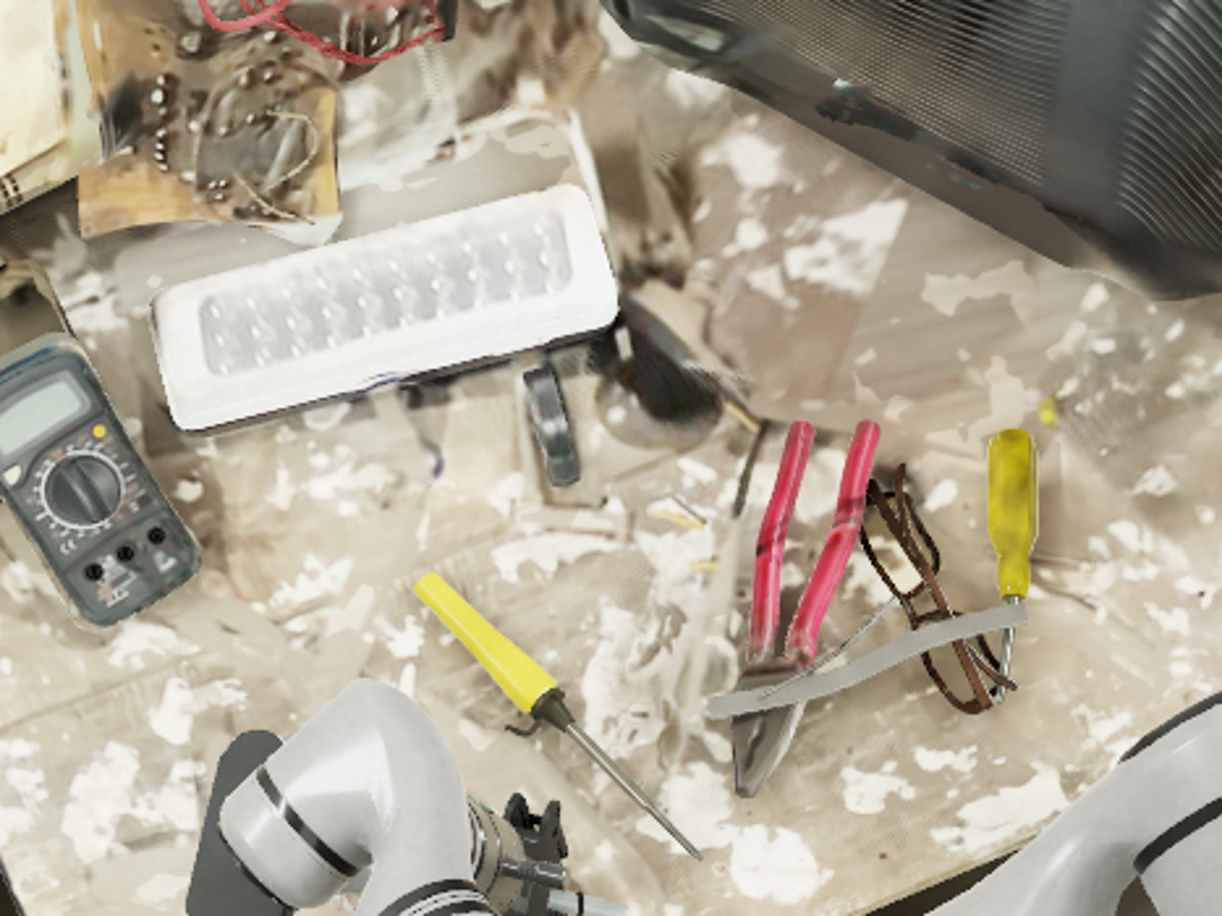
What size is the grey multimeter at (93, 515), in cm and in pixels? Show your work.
Physical span ≈ 15.4 cm
Edge pixels: (0, 359), (148, 606)
Span in the image = √((148 − 0)² + (606 − 359)²) = 288 px
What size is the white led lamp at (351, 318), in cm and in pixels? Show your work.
Physical span ≈ 25.0 cm
Edge pixels: (159, 369), (604, 253)
Span in the image = √((604 − 159)² + (369 − 253)²) = 460 px
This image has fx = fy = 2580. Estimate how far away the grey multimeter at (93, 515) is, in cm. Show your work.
Depth = focal length × physical span / span in the image = 2580 × 15.4 / 288 = 138.0 cm
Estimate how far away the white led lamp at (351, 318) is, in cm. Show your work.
Depth = focal length × physical span / span in the image = 2580 × 25.0 / 460 = 140.2 cm
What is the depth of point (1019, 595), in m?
1.352
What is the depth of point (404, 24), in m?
1.404
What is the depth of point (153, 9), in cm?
135.8
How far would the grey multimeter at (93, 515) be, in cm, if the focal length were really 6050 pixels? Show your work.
Depth = focal length × physical span / span in the image = 6050 × 15.4 / 288 = 323.5 cm
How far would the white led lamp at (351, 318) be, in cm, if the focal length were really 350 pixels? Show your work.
Depth = focal length × physical span / span in the image = 350 × 25.0 / 460 = 19.0 cm
